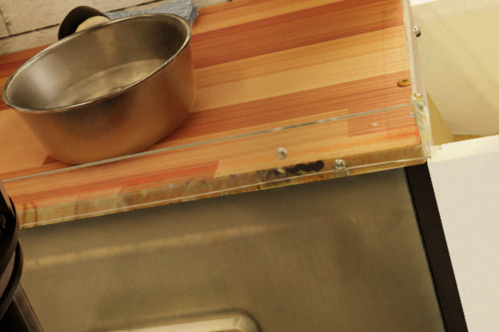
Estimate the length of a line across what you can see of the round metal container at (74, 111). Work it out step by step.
Actual size ≈ 10.2 cm
Edges: (24, 124), (192, 57)
Size in the image = sqrt((192 - 24)^2 + (124 - 57)^2) = 181 px
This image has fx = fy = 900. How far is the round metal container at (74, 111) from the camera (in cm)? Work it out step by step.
Distance from the camera = focal length * actual size / size in the image = 900 * 10.2 / 181 = 50.7 cm
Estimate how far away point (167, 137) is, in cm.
51.1
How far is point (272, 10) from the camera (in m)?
0.63
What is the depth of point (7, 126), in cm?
59.9
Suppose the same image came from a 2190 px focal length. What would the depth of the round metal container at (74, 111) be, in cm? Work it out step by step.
Distance from the camera = focal length * actual size / size in the image = 2190 * 10.2 / 181 = 123.4 cm
